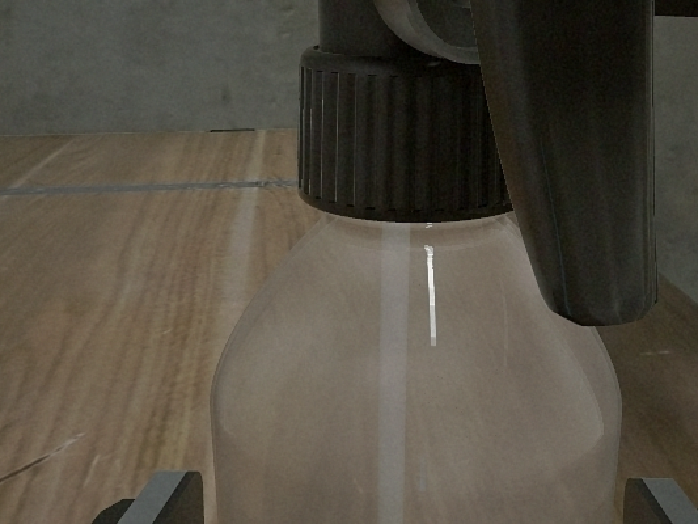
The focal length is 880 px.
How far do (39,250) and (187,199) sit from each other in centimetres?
12.8

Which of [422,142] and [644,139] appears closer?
[644,139]

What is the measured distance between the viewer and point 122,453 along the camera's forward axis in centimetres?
29.5

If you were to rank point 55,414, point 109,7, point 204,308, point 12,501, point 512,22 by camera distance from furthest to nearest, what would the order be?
1. point 109,7
2. point 204,308
3. point 55,414
4. point 12,501
5. point 512,22

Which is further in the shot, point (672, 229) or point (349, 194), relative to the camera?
point (672, 229)

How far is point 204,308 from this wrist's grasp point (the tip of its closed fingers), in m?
0.280

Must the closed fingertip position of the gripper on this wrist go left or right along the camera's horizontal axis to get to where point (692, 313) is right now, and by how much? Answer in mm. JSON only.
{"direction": "right", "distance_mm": 147}

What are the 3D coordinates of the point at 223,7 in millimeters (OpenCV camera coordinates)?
(-118, -239, 832)

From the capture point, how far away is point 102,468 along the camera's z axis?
286 millimetres

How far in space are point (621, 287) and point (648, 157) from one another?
1.2cm

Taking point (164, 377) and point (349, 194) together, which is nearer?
point (349, 194)

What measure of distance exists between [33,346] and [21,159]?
0.410 metres

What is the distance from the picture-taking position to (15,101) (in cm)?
84.7

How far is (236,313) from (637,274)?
1.127 ft

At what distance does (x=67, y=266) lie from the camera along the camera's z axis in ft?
1.569

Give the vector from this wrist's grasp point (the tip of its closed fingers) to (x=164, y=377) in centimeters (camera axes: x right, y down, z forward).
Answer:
(-8.3, 0.1, 19.8)

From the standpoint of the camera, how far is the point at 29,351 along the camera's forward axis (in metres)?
0.374

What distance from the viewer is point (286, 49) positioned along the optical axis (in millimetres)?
847

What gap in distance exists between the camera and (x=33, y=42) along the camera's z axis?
83.1 centimetres

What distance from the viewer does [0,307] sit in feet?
1.388

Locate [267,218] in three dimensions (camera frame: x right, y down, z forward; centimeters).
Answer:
(-5.2, -2.8, 56.3)

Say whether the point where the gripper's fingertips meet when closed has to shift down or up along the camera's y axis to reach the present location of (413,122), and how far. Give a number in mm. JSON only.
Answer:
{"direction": "up", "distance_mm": 61}

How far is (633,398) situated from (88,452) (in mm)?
194

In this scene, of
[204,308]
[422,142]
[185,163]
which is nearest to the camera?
[422,142]

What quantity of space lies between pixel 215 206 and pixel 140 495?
0.466 metres

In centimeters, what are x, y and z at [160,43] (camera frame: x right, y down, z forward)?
(-17.8, -20.6, 83.9)

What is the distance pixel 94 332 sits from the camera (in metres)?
0.393
